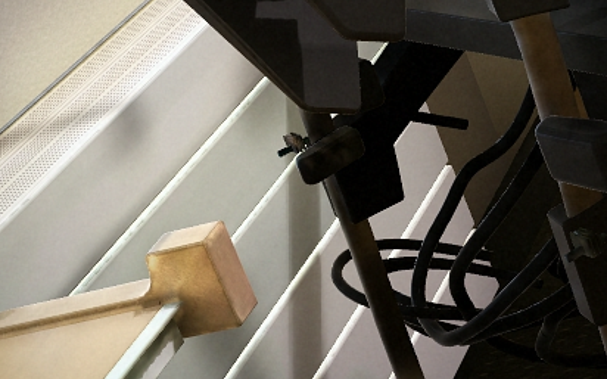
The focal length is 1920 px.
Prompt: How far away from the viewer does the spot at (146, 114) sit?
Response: Estimated at 1.41m.

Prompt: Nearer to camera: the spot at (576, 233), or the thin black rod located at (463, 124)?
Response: Closer: the spot at (576, 233)

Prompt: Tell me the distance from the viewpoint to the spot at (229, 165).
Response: 1.51m or so.

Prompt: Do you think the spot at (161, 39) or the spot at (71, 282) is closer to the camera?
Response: the spot at (71, 282)

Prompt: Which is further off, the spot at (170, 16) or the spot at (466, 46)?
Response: The spot at (170, 16) is more distant.

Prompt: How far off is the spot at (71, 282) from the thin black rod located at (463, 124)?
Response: About 0.39m apart.

